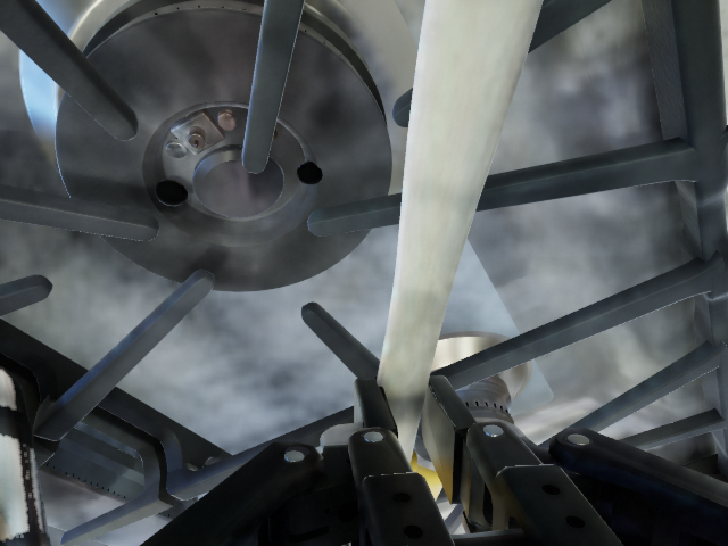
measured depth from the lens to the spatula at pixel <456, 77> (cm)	9.6
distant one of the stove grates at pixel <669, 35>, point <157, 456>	point <157, 456>
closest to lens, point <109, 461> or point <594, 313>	point <594, 313>
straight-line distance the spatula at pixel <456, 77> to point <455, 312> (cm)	23.2
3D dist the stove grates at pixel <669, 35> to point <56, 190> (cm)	23.2
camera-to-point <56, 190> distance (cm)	22.9
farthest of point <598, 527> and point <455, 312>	point <455, 312>
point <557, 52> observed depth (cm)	17.2
